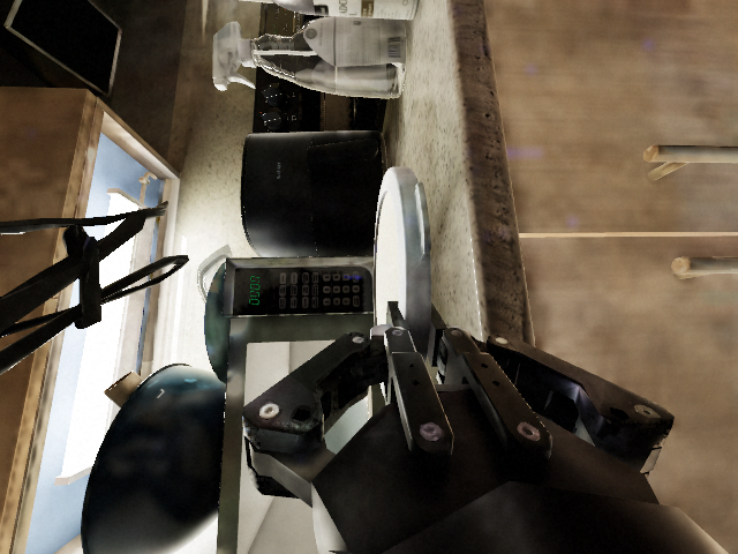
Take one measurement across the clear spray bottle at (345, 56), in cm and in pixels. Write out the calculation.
Actual size ≈ 21.8 cm
Opposite edges: (251, 52), (406, 59)
Size in pixels = sqrt((406 - 251)^2 + (59 - 52)^2) = 155 px
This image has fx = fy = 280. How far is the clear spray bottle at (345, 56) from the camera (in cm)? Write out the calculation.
Distance from the camera = focal length * actual size / size in pixels = 280 * 21.8 / 155 = 39.4 cm
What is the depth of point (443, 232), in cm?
25.3
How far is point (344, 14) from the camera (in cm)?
32.9
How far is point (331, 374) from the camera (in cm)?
10.0
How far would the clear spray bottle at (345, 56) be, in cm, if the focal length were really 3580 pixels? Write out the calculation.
Distance from the camera = focal length * actual size / size in pixels = 3580 * 21.8 / 155 = 503.5 cm
